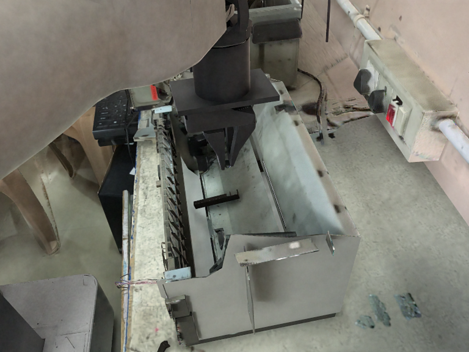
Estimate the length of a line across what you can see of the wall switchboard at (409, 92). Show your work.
Actual size ≈ 10.0 cm
Opposite edges: (380, 120), (426, 76)
Size in the image = √((426 - 380)² + (120 - 76)²) = 64 px
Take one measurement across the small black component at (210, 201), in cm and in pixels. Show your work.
Actual size ≈ 6.5 cm
Opposite edges: (194, 206), (239, 193)
Size in the image = √((239 - 194)² + (206 - 193)²) = 47 px
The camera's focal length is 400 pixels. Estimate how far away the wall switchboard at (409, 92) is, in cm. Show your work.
Distance from the camera = focal length × actual size / size in the image = 400 × 10.0 / 64 = 62.5 cm
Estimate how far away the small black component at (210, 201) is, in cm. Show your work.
Distance from the camera = focal length × actual size / size in the image = 400 × 6.5 / 47 = 55.3 cm
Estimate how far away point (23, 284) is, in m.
1.20
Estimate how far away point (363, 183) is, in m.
0.64
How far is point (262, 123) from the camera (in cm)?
55.2
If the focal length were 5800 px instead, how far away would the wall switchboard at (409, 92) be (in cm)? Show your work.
Distance from the camera = focal length × actual size / size in the image = 5800 × 10.0 / 64 = 906.2 cm
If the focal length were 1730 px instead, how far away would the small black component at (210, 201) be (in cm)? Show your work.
Distance from the camera = focal length × actual size / size in the image = 1730 × 6.5 / 47 = 239.3 cm
